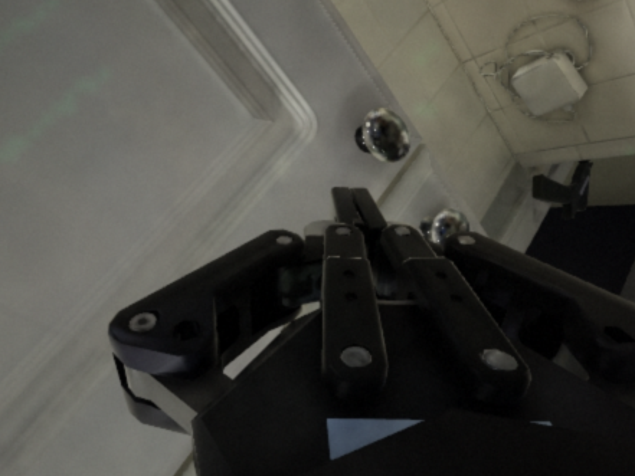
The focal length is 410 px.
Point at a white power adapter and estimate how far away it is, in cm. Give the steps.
Pixel: (542, 88)
Endpoints: (533, 60), (566, 110)
Span in pixels = sqrt((566 - 533)^2 + (110 - 60)^2) = 60 px
Physical span ≈ 10.0 cm
Depth = focal length * physical span / span in pixels = 410 * 10.0 / 60 = 68.3 cm
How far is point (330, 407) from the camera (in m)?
0.072
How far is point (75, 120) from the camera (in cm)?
16.4
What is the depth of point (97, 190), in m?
0.169
